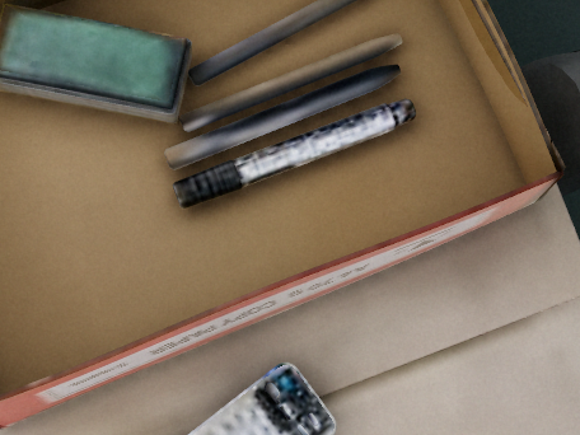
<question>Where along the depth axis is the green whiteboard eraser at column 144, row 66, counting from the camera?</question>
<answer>around 59.8cm</answer>
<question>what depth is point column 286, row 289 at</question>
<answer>around 55.5cm</answer>
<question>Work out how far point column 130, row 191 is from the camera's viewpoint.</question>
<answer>around 61.8cm</answer>
